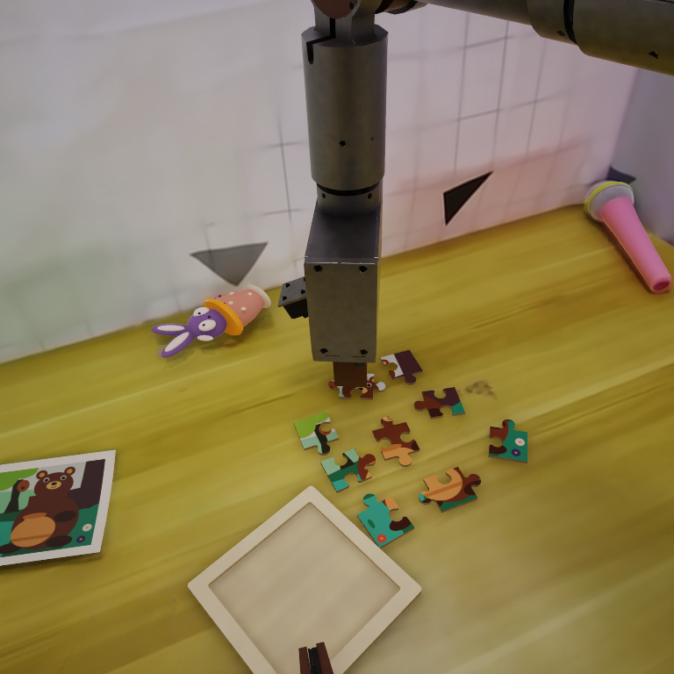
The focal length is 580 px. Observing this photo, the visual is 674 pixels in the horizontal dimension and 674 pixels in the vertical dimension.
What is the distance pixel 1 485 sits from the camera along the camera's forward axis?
44.1 cm

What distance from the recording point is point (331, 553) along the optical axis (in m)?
0.392

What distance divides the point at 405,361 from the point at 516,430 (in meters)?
0.116

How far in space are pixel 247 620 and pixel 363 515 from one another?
0.338 ft

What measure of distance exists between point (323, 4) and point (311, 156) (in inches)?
3.29

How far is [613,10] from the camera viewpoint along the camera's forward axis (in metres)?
0.217

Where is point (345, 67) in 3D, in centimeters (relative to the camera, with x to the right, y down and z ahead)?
(0.4, -14.5, 31.1)

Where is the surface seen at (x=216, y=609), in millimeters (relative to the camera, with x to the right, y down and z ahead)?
(-76, 171, 365)

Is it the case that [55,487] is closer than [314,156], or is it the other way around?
[314,156]

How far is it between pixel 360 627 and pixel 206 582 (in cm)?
10.3

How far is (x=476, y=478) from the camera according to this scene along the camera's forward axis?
433mm

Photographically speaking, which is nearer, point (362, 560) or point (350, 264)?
point (350, 264)

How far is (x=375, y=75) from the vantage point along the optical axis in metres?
0.321

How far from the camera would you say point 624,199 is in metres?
0.660

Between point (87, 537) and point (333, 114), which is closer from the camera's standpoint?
point (333, 114)

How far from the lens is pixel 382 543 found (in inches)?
15.61

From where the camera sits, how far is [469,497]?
1.382 ft
